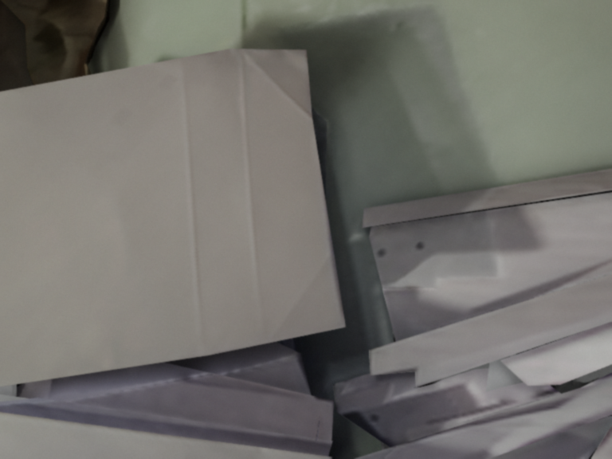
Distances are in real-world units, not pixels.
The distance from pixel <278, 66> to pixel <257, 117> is 29 millimeters.
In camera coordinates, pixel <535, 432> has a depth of 166 millimeters.
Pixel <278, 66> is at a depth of 206 millimeters.
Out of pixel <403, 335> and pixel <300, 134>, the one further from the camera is pixel <403, 335>.
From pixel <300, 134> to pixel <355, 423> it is 166 millimeters.
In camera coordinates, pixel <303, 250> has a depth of 199 millimeters.
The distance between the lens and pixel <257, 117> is 202 millimeters.
